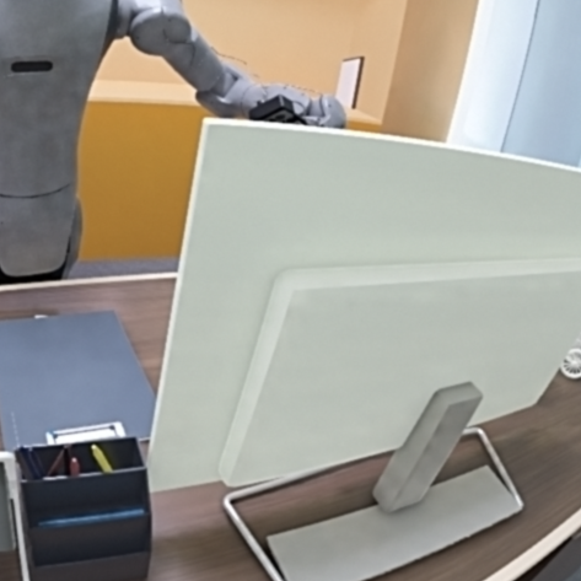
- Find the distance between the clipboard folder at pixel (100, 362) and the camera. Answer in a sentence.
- The depth is 83.2 centimetres.
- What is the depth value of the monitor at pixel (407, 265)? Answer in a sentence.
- I'd say 50.8 centimetres.
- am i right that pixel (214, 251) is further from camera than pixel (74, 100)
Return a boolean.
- false
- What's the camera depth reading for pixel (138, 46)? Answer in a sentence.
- The camera is 89.7 centimetres from pixel (138, 46).
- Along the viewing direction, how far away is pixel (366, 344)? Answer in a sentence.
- Pixel (366, 344) sits about 50.5 centimetres away.
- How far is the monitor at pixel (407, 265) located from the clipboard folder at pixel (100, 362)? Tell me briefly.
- Best guess: 54.6 centimetres.
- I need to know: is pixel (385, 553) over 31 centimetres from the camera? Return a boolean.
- true
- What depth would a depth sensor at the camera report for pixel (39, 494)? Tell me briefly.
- 46.4 centimetres, roughly.
